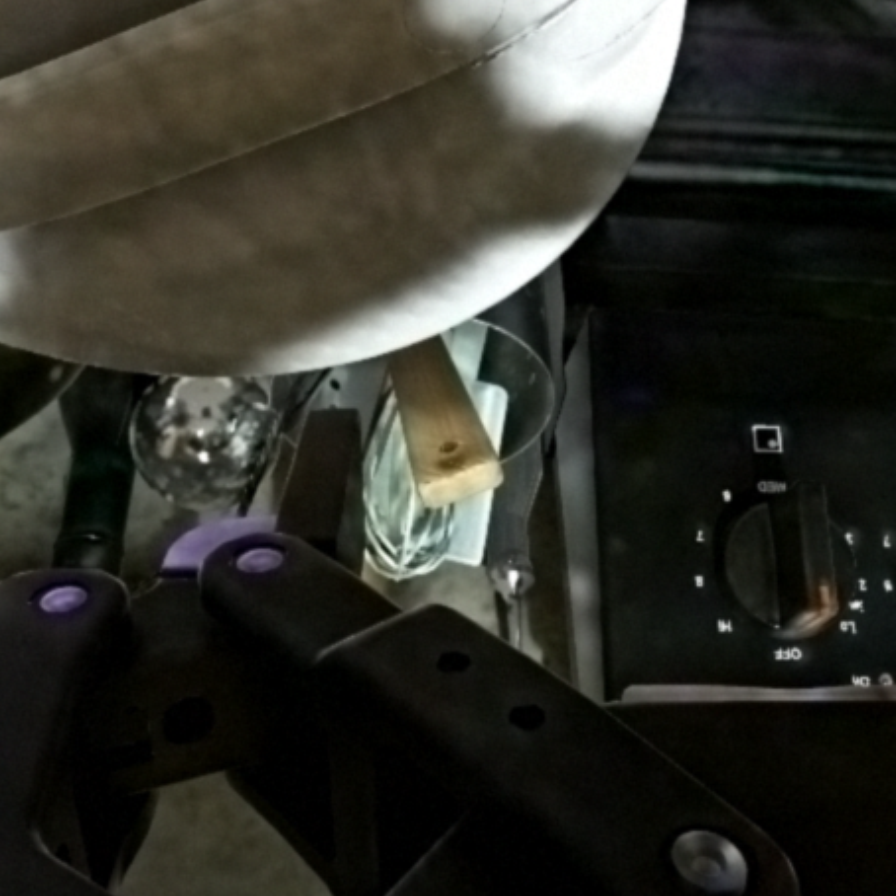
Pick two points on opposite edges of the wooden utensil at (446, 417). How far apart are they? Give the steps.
True size ≈ 2.5 cm
Endpoints: (402, 433), (475, 407)
Size in pixels = sqrt((475 - 402)^2 + (433 - 407)^2) = 77 px
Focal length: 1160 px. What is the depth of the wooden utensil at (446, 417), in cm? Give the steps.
Depth = focal length * true size / size in pixels = 1160 * 2.5 / 77 = 37.7 cm
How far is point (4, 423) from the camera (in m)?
0.43
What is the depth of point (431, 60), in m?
0.24
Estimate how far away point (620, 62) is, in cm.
27.4
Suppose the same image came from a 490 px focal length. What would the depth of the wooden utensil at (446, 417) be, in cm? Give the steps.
Depth = focal length * true size / size in pixels = 490 * 2.5 / 77 = 15.9 cm
